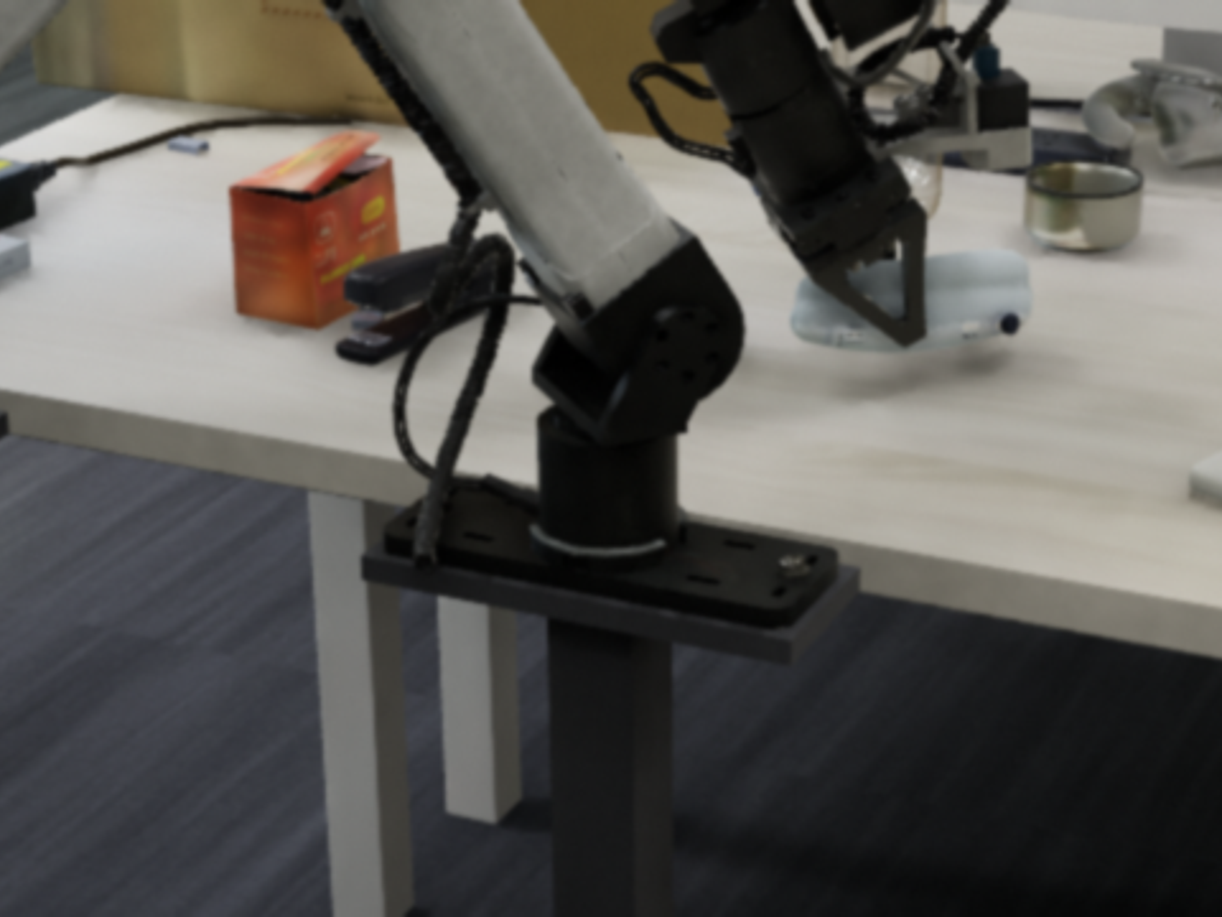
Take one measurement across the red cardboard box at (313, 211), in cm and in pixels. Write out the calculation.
True size ~ 10.8 cm
Endpoints: (310, 147), (320, 330)
Size in pixels = sqrt((320 - 310)**2 + (330 - 147)**2) = 183 px
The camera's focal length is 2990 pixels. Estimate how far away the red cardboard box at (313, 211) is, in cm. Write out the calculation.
Distance from the camera = focal length * true size / size in pixels = 2990 * 10.8 / 183 = 176.5 cm
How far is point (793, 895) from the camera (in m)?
2.495
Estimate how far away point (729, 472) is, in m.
1.473
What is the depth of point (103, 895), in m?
2.498
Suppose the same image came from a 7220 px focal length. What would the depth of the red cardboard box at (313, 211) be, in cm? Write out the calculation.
Distance from the camera = focal length * true size / size in pixels = 7220 * 10.8 / 183 = 426.1 cm
